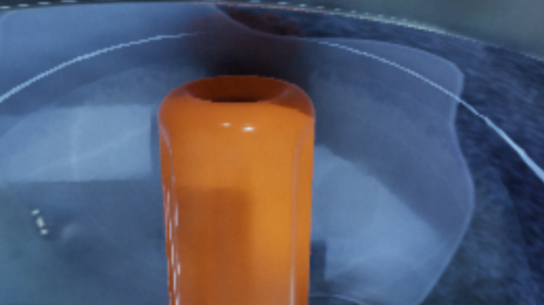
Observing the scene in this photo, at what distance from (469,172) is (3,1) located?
0.106 meters

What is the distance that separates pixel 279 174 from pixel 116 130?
5.3 cm

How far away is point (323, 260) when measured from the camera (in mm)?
145

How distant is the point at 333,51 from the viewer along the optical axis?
0.085 m

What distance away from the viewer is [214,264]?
0.080m

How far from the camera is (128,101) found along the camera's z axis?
0.328ft

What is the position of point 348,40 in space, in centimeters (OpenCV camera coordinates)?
(1.5, -2.3, 8.0)

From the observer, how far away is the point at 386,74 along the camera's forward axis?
8.9 cm

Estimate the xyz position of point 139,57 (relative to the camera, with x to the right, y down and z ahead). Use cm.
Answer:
(-2.8, -2.1, 8.7)

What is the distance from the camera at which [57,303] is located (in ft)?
0.464

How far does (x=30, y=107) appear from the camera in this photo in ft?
0.305

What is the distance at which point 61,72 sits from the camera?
0.086 metres

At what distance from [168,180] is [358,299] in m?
0.094

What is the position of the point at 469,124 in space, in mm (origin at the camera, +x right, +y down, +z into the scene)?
(44, -7, 94)

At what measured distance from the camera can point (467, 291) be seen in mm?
133
